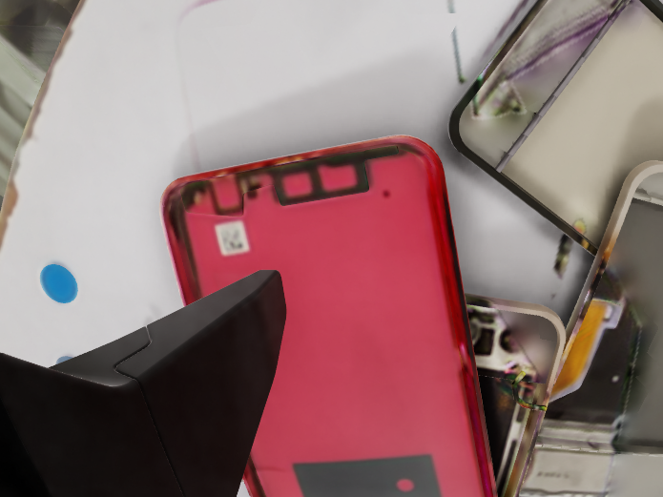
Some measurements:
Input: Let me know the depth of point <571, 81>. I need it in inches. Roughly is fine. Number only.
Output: 5
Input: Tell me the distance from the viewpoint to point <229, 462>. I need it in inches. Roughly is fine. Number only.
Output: 4
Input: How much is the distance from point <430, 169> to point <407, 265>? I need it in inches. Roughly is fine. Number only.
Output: 1
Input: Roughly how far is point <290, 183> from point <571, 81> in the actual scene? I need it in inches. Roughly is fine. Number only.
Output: 3
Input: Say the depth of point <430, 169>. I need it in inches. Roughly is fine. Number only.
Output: 5
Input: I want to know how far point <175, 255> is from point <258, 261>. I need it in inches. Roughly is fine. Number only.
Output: 1
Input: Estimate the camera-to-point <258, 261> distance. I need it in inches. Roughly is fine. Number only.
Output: 6
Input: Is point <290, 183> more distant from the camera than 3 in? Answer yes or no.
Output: Yes
